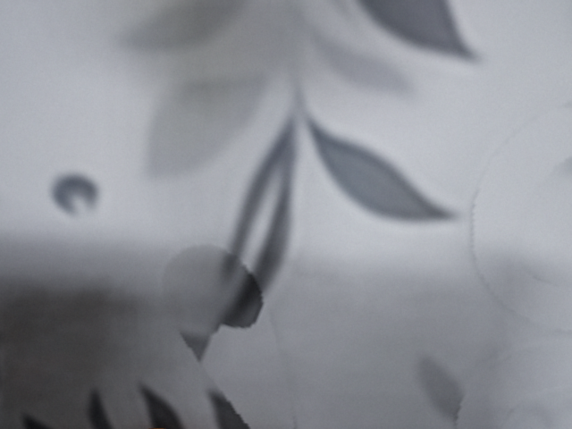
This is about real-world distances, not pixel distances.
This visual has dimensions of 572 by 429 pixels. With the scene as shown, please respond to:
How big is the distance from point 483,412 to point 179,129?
89mm

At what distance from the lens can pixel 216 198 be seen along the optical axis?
0.135m

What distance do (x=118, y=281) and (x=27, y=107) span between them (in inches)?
1.49

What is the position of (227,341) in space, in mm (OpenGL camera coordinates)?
(-12, -26, -146)

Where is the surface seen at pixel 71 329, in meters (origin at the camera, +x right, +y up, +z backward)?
(-0.044, -0.024, -0.146)

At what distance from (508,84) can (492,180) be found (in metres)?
0.018

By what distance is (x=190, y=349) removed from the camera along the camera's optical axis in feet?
0.483

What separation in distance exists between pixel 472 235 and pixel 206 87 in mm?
58

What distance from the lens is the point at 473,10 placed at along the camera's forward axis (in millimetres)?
122

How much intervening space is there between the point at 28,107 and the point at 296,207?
0.173ft

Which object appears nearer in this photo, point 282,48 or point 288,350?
point 282,48

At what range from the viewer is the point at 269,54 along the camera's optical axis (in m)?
0.125

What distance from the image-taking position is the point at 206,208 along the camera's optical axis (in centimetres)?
13.6

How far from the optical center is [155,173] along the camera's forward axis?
133 mm

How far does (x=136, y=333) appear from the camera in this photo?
0.146 meters

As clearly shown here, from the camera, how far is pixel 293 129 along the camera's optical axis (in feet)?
0.425

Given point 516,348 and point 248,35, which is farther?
point 516,348

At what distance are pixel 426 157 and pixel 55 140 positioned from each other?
0.227 feet

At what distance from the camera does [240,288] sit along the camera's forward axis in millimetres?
142

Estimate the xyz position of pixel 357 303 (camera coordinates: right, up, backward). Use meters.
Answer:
(0.014, -0.018, -0.143)

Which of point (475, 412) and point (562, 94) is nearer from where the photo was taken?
point (562, 94)
